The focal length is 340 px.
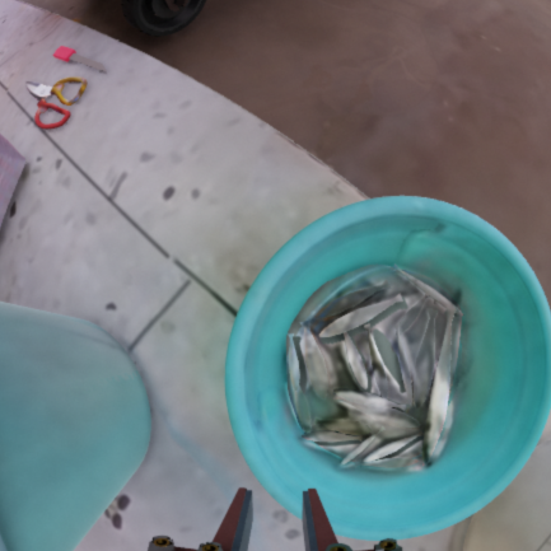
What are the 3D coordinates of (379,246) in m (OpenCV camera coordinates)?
(0.101, -0.029, 0.314)

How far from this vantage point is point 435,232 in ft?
0.927

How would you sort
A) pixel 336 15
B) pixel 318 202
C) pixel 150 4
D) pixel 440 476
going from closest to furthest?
pixel 440 476 < pixel 318 202 < pixel 150 4 < pixel 336 15

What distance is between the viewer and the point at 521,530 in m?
0.217

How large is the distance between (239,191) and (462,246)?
0.255m

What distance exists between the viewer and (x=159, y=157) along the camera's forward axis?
1.339 ft

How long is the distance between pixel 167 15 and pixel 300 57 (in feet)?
0.854

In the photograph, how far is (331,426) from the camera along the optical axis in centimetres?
32.1

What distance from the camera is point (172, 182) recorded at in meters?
0.401

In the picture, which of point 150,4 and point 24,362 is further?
point 150,4

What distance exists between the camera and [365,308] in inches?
12.77

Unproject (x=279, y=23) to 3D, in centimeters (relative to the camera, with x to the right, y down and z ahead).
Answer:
(0.4, -48.2, 51.7)

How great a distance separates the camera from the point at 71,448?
18.8 cm

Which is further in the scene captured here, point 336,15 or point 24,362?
point 336,15

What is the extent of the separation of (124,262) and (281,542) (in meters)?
0.411

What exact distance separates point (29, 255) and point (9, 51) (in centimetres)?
58.3

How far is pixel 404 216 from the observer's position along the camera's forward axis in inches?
10.48
